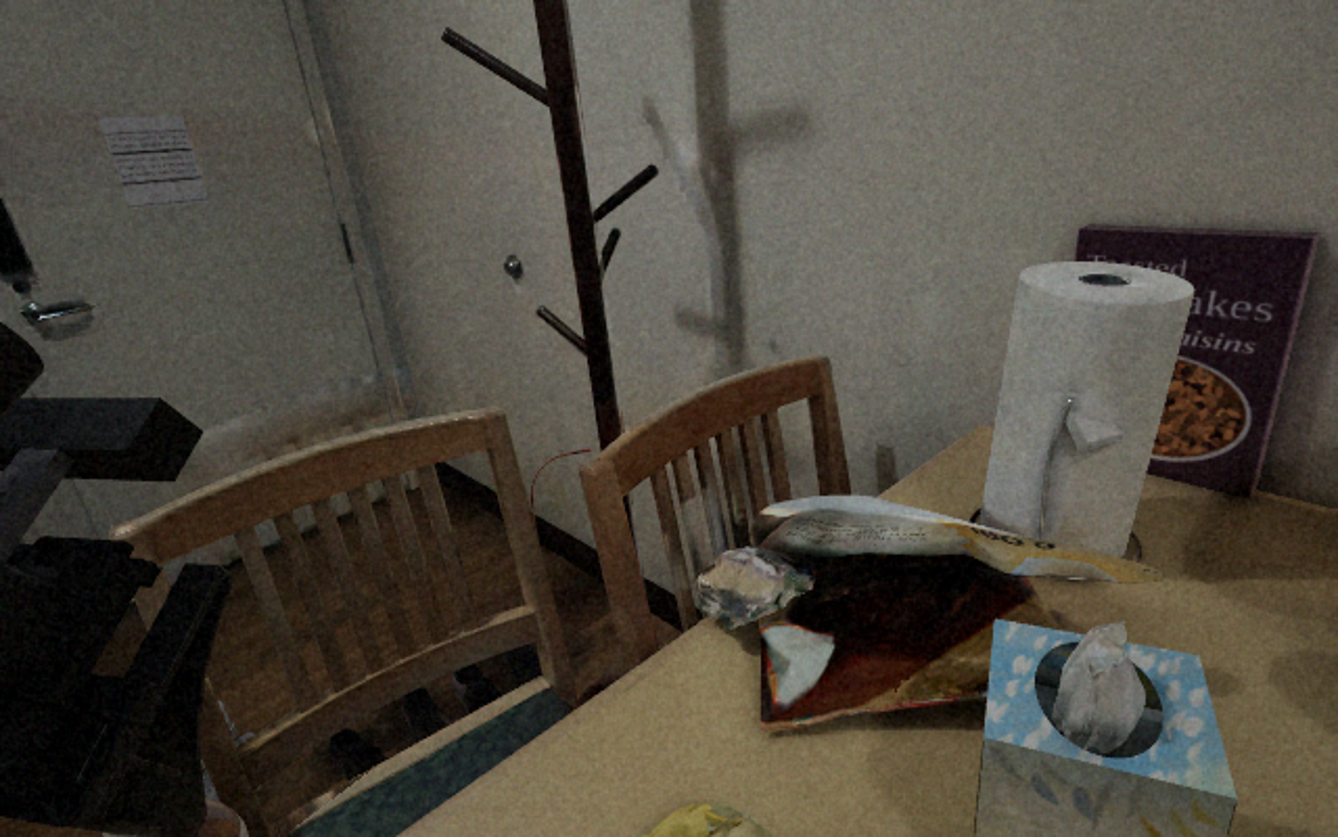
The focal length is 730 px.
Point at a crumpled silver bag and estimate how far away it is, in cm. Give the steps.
Pixel: (732, 599)
Opposite edges: (740, 548), (766, 614)
Span in pixels = sqrt((766 - 740)**2 + (614 - 548)**2) = 71 px
Actual span ~ 6.7 cm
Distance from the camera = focal length * actual span / span in pixels = 730 * 6.7 / 71 = 68.9 cm
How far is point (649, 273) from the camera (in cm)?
151.7
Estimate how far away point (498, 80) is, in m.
1.683
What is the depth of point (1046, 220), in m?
0.921
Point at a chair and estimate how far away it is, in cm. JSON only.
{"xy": [636, 457], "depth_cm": 89.2}
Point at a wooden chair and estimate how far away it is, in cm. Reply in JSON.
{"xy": [216, 517], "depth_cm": 86.2}
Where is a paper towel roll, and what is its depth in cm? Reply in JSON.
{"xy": [1125, 360], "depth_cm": 63.1}
